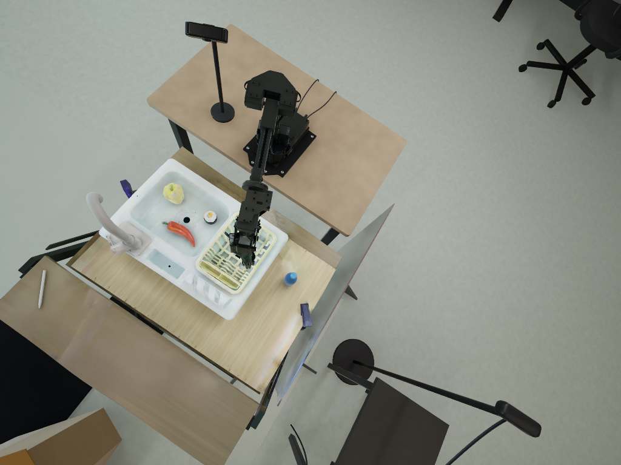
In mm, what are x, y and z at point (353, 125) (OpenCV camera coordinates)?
(155, -382, 1094)

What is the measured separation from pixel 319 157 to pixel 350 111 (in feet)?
0.766

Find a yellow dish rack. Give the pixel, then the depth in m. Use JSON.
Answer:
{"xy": [213, 270], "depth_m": 0.789}

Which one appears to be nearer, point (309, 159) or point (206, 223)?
point (206, 223)

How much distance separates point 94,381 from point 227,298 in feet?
1.038

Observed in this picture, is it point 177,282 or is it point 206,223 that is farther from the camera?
point 206,223

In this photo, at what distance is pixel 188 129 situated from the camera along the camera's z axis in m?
0.975

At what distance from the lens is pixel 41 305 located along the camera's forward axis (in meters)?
0.673

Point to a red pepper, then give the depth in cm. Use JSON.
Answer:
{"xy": [182, 232], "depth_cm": 80.8}

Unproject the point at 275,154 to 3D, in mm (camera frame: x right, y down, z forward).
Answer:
(-101, -228, 890)

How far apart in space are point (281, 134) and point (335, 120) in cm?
30.0

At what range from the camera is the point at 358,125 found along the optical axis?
1098 mm

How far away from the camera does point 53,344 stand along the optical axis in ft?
2.156

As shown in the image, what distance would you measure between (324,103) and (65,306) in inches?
37.78

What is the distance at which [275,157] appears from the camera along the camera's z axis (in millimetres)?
939

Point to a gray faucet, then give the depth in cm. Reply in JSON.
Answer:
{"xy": [127, 238], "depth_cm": 66.9}

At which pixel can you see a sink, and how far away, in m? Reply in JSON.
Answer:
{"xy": [164, 247], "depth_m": 0.753}

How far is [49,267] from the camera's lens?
0.697 meters

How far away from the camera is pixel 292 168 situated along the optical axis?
0.999 m

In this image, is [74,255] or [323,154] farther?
[323,154]

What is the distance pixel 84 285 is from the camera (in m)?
0.700
